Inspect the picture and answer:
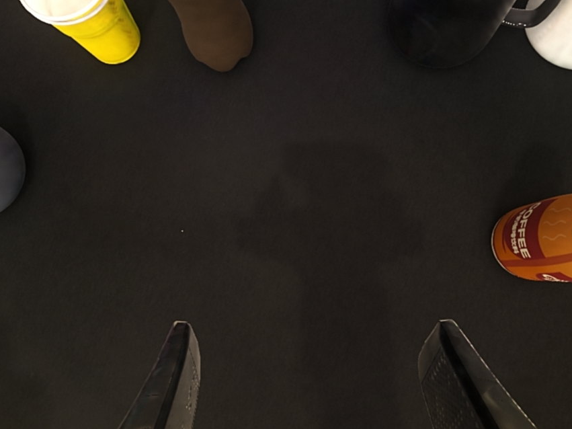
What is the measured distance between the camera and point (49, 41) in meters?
0.388

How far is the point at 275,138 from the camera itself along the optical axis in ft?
1.196

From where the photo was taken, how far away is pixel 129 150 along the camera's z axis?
0.369m

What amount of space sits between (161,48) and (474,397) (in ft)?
1.273

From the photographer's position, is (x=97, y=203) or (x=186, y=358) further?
(x=97, y=203)

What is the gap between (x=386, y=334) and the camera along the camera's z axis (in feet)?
1.106

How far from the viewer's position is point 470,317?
1.103 feet

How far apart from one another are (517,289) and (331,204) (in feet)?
0.554

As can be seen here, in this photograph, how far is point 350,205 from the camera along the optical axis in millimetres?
353

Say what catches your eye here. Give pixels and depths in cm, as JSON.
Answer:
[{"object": "orange brown coffee bottle", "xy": [546, 245], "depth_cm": 26.5}, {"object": "yellow cup", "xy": [122, 33], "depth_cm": 34.9}]

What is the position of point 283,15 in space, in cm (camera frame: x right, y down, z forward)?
(-0.3, -19.0, 38.1)

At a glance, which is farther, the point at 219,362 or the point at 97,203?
the point at 97,203

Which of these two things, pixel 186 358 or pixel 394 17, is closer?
pixel 186 358

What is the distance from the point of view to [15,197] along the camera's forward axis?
0.358 metres

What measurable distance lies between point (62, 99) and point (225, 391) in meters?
0.310

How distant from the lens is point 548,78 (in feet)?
1.186

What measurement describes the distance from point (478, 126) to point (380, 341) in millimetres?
206

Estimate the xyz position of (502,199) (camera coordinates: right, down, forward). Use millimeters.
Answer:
(185, -13, 348)
